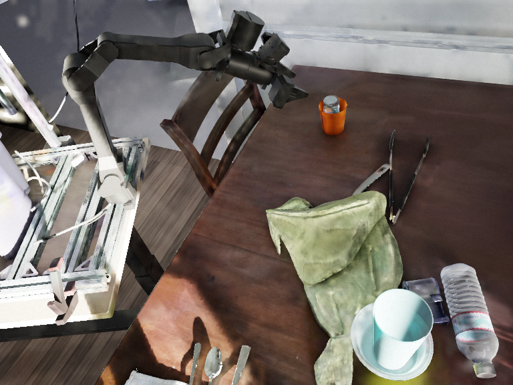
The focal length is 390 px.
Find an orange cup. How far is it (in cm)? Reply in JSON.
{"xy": [328, 124], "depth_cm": 108.3}
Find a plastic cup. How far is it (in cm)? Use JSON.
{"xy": [399, 329], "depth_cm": 69.2}
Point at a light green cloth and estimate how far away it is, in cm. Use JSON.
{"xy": [359, 248], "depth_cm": 81.4}
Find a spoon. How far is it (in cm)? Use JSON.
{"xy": [213, 361], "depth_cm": 74.8}
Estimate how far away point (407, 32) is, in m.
1.152
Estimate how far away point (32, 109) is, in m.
1.113
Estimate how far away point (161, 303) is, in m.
0.853
